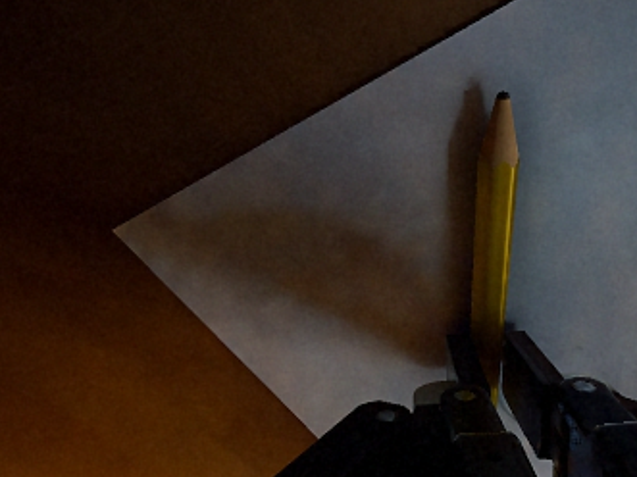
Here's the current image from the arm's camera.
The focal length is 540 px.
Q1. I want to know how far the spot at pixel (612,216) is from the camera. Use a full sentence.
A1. The spot at pixel (612,216) lies at roughly 13.9 centimetres from the camera.

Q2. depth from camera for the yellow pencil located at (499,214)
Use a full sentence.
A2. Relative to the camera, the yellow pencil located at (499,214) sits at a depth of 13.2 centimetres.

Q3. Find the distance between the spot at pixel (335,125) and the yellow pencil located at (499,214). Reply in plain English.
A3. Straight-line distance, the spot at pixel (335,125) to the yellow pencil located at (499,214): 4.5 centimetres.

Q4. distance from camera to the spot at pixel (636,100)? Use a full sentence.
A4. The scene depth at the spot at pixel (636,100) is 12.4 centimetres.

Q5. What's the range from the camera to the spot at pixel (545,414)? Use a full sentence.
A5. The spot at pixel (545,414) is at a depth of 12.4 centimetres.

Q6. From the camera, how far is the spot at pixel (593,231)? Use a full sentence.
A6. In this image, the depth of the spot at pixel (593,231) is roughly 14.1 centimetres.

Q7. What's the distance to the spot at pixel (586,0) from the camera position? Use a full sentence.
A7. The distance from the camera to the spot at pixel (586,0) is 11.5 centimetres.

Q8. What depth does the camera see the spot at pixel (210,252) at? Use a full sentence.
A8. The estimated depth of the spot at pixel (210,252) from the camera is 15.3 centimetres.

